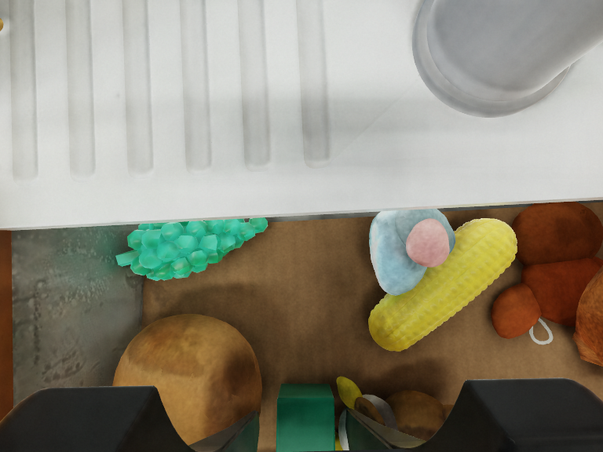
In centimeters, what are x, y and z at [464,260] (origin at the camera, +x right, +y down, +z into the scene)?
(8.2, 1.7, 15.0)

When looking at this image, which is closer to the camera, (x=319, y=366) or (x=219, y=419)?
(x=219, y=419)

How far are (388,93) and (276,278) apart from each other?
131 millimetres

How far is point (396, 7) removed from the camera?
0.092m

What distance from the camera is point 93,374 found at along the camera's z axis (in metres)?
0.145

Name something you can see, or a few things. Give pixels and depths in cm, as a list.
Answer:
- light blue plush (406, 244): 13.9 cm

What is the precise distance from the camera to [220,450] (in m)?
0.083

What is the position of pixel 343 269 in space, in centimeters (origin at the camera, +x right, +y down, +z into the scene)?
(2.7, 2.8, 19.0)

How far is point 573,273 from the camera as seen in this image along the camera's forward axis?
166mm

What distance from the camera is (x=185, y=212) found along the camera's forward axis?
9.3cm

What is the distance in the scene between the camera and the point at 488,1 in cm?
6.3

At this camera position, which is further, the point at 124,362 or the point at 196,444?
the point at 124,362

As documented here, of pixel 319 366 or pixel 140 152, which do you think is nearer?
pixel 140 152

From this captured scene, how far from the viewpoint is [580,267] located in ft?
0.548

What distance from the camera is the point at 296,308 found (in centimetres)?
18.8

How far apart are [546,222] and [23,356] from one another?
25.3cm

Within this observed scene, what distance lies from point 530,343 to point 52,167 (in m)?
0.241

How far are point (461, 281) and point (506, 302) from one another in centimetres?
4.6
